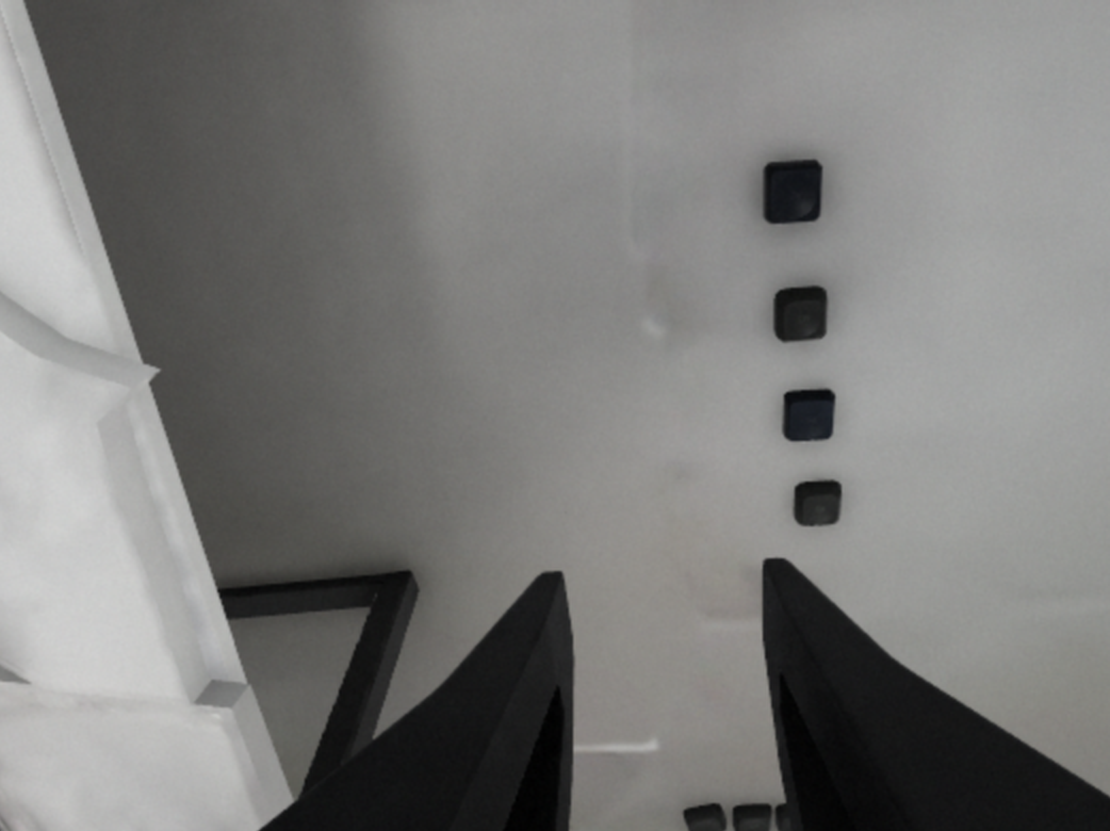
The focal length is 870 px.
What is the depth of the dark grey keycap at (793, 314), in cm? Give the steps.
Real span ≈ 1.7 cm
Opposite edges: (773, 314), (826, 314)
Span in pixels = 826 - 773 = 53 px
Depth = focal length · real span / span in pixels = 870 · 1.7 / 53 = 27.9 cm
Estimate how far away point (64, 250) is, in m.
0.123
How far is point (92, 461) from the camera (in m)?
0.133
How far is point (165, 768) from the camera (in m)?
0.168
